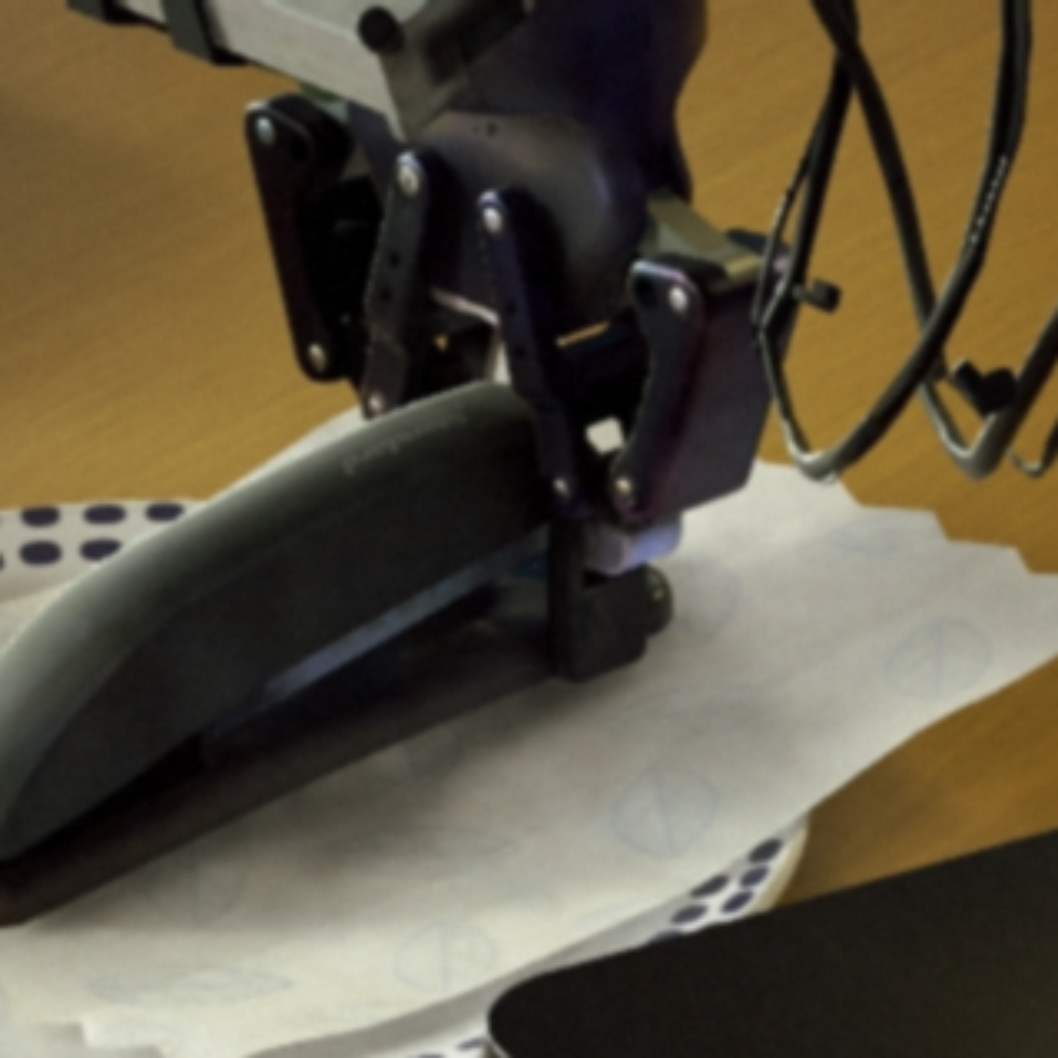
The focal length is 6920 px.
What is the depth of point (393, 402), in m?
1.407
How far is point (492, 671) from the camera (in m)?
1.395
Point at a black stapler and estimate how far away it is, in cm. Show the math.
Location: (240, 631)
Edges: (169, 524), (294, 792)
Span in pixels = sqrt((294 - 169)^2 + (792 - 524)^2) = 296 px
Physical span ≈ 6.0 cm
Distance from the camera = focal length * physical span / span in pixels = 6920 * 6.0 / 296 = 140.3 cm
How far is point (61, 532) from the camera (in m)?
1.468
